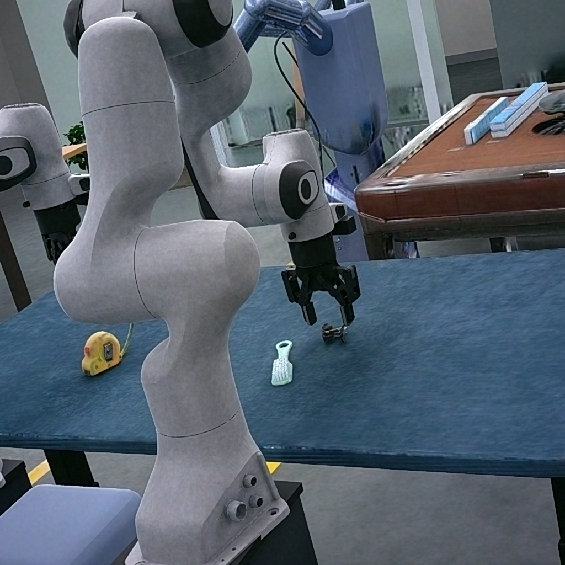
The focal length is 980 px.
Point (88, 9) lies at roughly 119 cm from the camera.
Of point (370, 191) and the yellow tape measure @ (107, 353), the shallower in depth is the yellow tape measure @ (107, 353).
Relative to the camera, point (220, 377) sits at a depth of 118 cm.
With point (213, 312) set to zero depth, point (374, 319) sits at 64 cm.
The camera is separated from point (149, 517) by 117 cm.
Point (149, 163) lies at roughly 111 cm from the camera.
